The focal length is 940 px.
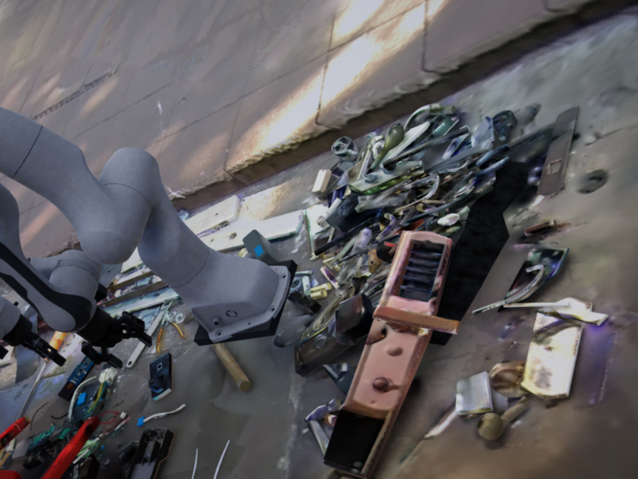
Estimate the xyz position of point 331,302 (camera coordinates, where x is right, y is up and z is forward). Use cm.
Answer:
(2.5, -13.1, 197.6)

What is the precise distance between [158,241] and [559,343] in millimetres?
759

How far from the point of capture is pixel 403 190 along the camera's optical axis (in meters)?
1.98

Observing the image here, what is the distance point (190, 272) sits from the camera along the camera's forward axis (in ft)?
5.97

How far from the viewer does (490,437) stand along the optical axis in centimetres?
152.6

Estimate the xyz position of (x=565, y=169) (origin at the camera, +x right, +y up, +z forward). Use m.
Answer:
(0.482, 0.137, 1.840)

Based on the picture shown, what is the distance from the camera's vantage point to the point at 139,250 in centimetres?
182.4

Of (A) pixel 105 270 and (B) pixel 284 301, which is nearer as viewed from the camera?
(B) pixel 284 301

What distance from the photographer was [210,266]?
1845 millimetres

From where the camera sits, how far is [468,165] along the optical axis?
1.92 metres

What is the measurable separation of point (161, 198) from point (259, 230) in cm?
54.5

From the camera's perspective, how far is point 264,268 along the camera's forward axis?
6.136 feet

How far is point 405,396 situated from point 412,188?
48.7 centimetres

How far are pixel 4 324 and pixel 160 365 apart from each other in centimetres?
37.9

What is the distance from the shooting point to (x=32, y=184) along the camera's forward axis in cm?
166.7

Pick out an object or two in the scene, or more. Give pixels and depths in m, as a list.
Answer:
- long black casing (158, 450): 2.011 m

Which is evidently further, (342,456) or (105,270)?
(105,270)

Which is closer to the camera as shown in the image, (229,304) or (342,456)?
(342,456)
